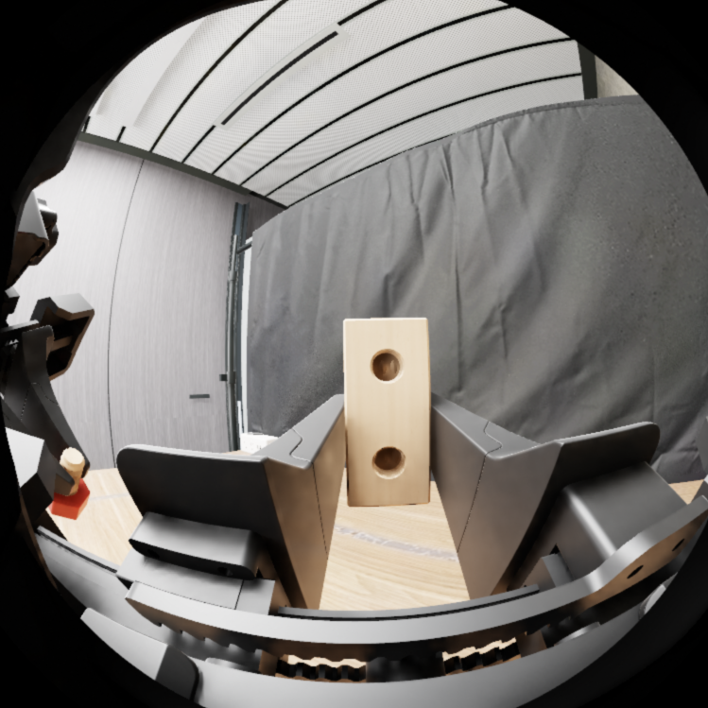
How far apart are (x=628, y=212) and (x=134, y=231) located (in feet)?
7.028

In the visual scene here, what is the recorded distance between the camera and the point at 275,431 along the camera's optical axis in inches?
36.47

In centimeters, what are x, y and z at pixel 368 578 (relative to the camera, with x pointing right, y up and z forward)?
(1.5, -23.7, 26.7)

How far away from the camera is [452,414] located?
0.275ft

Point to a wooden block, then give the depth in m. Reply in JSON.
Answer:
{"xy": [382, 369], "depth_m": 0.100}

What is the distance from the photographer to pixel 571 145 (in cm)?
42.8

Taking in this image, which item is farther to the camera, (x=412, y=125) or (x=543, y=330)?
(x=412, y=125)

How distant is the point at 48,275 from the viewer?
100.0 centimetres

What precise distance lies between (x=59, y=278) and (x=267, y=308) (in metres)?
1.276

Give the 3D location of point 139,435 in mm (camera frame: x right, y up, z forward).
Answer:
(-1199, -454, 1398)

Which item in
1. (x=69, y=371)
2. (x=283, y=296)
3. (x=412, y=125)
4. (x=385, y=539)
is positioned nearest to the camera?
(x=385, y=539)

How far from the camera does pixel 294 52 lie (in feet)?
2.907

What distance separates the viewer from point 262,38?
0.779 meters

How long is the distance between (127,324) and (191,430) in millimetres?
739

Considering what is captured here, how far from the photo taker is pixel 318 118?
1.363m

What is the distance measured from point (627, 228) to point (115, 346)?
2.049 metres

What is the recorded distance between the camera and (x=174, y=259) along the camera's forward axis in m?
1.637

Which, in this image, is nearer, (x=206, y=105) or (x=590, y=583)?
(x=590, y=583)
